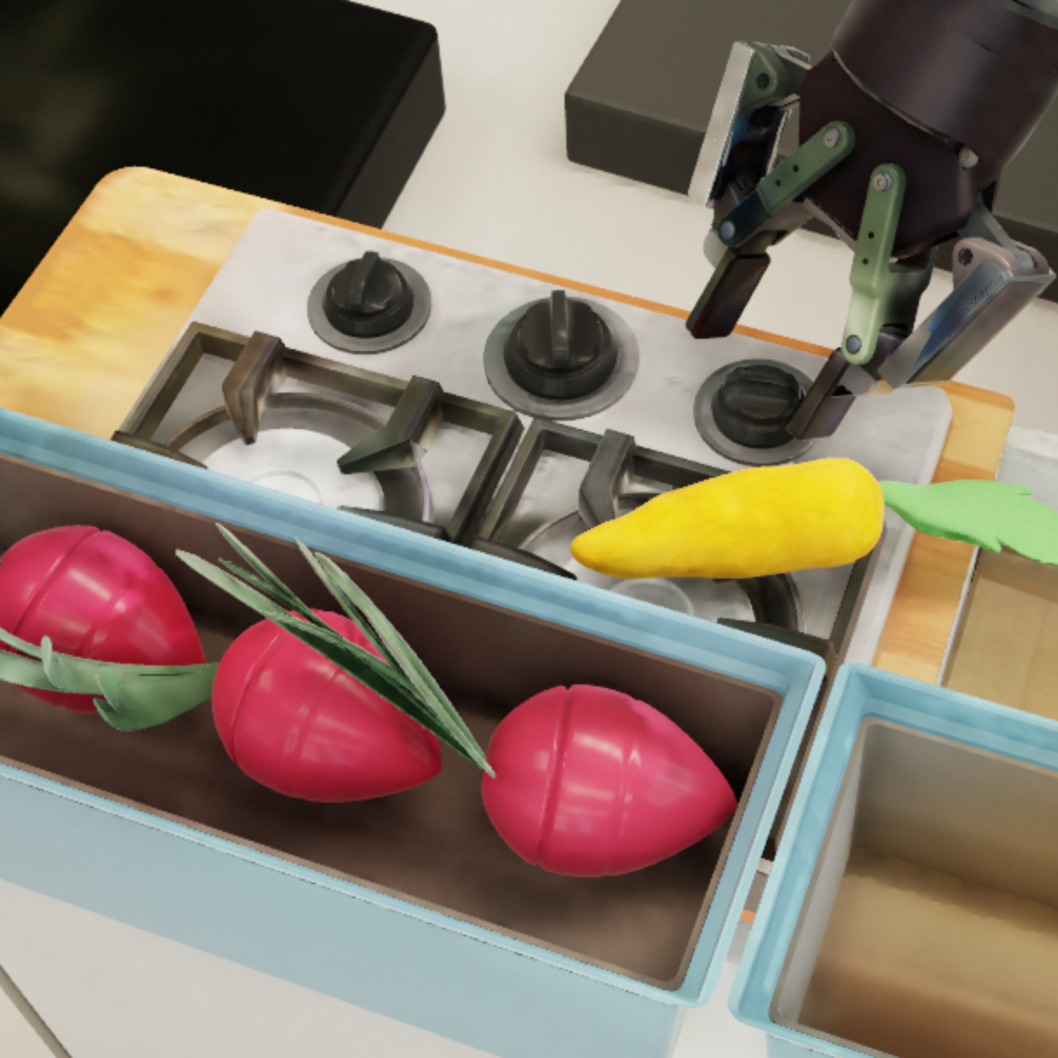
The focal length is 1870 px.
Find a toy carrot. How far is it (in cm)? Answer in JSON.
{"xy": [678, 530], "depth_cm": 62.2}
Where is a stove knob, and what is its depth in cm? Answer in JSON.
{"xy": [553, 329], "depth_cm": 69.5}
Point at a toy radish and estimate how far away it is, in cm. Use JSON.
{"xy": [28, 595], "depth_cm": 48.3}
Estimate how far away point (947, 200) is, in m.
0.61
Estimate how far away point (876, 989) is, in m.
0.49
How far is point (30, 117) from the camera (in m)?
1.48
